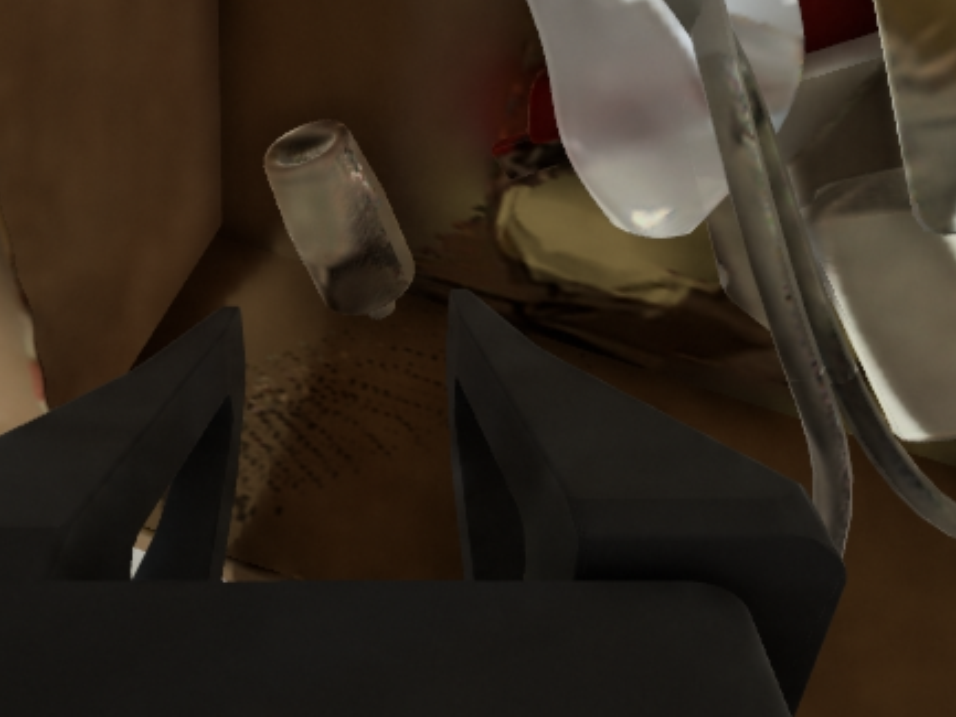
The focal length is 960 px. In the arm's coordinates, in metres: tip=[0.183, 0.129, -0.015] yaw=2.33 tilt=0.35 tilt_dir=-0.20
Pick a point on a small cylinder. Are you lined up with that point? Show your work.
Small cylinder: at (327, 179)
Where the gripper would land: (406, 190)
Offset right in the picture ≈ -0.010 m
Offset up in the picture ≈ 0.012 m
Picture right, in the arm's axes = (cos(yaw), sin(yaw)) = (cos(2.33), sin(2.33)) = (-0.688, 0.725)
Picture up, in the arm's axes = (-sin(yaw), cos(yaw)) = (-0.725, -0.688)
Move = offset right × picture right + offset up × picture up = -0.010 × (-0.688, 0.725) + 0.012 × (-0.725, -0.688) = (-0.002, -0.016) m
Target = tip + move = (0.183, 0.129) + (-0.002, -0.016) = (0.181, 0.113) m
Distance to move = √((-0.002)² + (-0.016)²) = 0.016 m
Lined up (within 0.02 m)? 0.016 < 0.02, so yes
